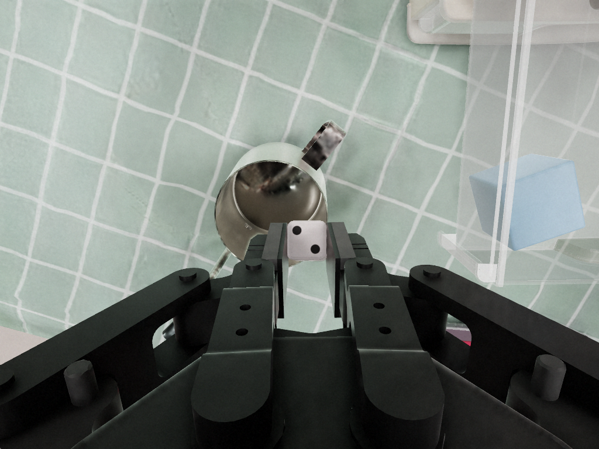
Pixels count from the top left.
Query: How far does the camera sit from the spot at pixel (372, 315), in centimetres? A rough figure will do. Write numbers in words.
Result: eight centimetres
Query: In this image, is the spot at pixel (369, 350) over 10 centimetres away from the camera?
Result: no
Query: Tell me the distance between the camera and the spot at pixel (549, 338). (Unit: centimetres) A rough figure will do. Write numbers in words.
Result: eight centimetres
Query: depth from camera for the spot at pixel (7, 388)
(Unit: centimetres) A rough figure will do. Write numbers in words.
Result: seven centimetres
Query: Has the spot at pixel (237, 331) got more than 5 centimetres of space between it and the camera?
Result: yes
Query: does the spot at pixel (307, 364) exceed 4 centimetres in distance from the camera
Result: yes
